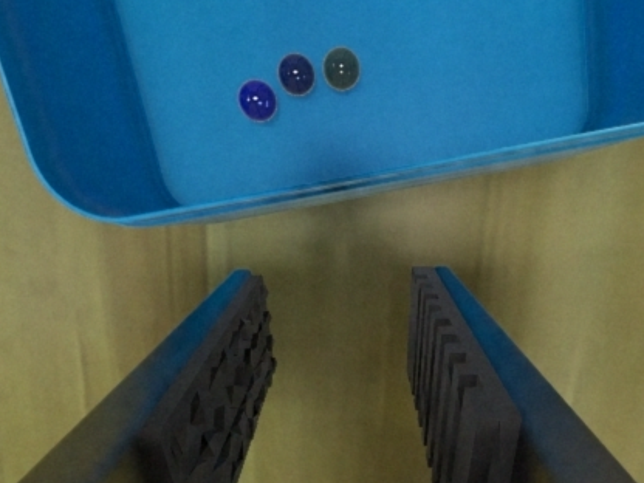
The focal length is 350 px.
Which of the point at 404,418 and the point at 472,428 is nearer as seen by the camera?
the point at 472,428

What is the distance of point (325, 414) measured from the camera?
0.17 metres

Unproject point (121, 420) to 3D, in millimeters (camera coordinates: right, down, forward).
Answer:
(-18, 16, 32)

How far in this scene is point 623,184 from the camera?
0.14 meters

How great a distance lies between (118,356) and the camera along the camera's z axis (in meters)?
0.17

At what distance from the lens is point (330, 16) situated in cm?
15.2

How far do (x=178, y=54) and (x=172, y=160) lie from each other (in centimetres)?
4.1

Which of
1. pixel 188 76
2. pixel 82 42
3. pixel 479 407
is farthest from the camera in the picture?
pixel 188 76

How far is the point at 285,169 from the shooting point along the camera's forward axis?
15.8cm

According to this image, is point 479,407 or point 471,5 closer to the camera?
point 479,407

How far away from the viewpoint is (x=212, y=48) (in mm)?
158

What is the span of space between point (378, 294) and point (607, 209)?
0.11 meters

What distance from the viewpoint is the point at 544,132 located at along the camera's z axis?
14.4cm

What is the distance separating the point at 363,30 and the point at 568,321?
0.519 feet

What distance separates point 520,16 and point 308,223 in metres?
0.12

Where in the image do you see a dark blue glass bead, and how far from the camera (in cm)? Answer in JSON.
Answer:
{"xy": [296, 84], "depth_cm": 14.2}

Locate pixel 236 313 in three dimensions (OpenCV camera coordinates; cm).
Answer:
(-1.2, 1.1, 5.2)

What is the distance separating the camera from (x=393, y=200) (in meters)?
0.15
